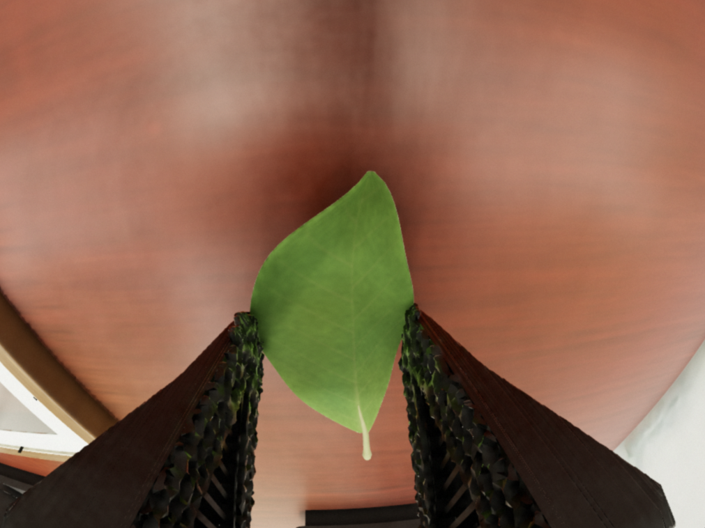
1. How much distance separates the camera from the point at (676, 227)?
Roughly 13.7 centimeters.
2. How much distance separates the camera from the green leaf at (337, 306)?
Roughly 9.6 centimeters.
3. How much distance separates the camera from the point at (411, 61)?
Roughly 9.7 centimeters.
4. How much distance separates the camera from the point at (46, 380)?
Roughly 14.7 centimeters.
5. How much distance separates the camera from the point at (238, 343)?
Roughly 7.8 centimeters.
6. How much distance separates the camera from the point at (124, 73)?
Roughly 8.9 centimeters.
